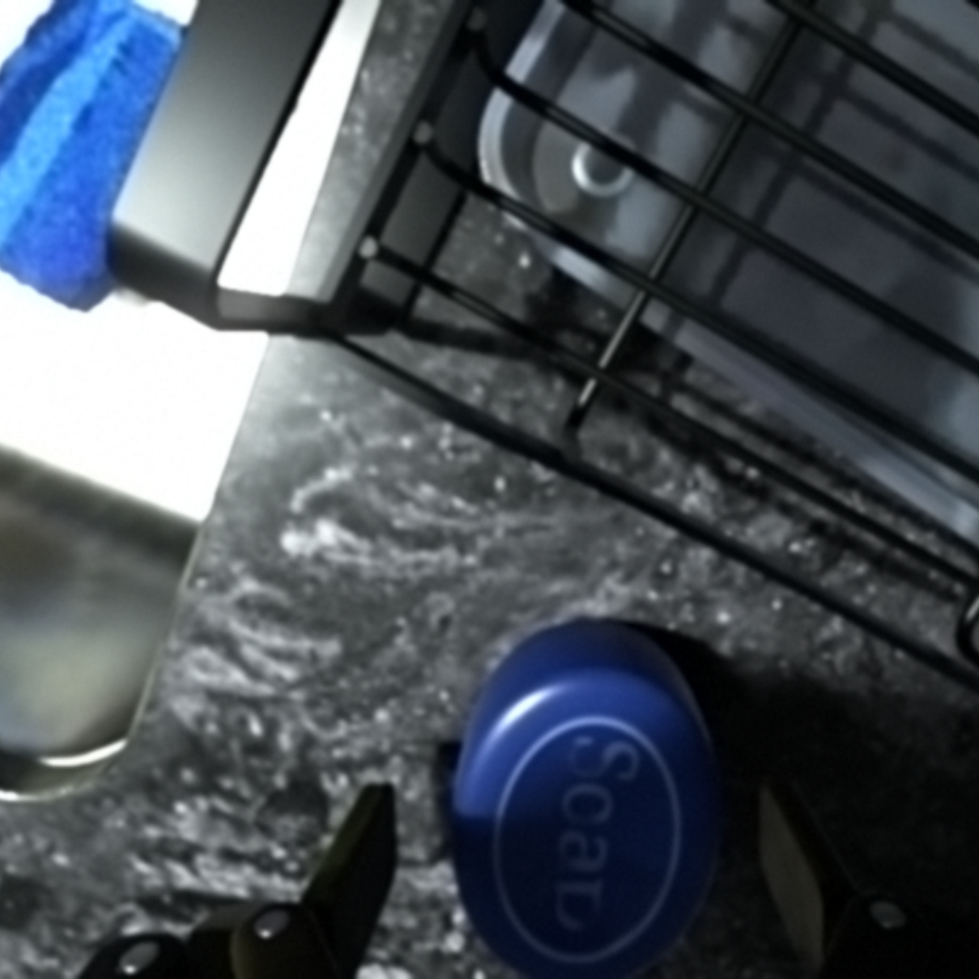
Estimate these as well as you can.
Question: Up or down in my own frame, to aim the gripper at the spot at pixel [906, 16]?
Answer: up

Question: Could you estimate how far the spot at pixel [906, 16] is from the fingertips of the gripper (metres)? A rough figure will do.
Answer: 0.17

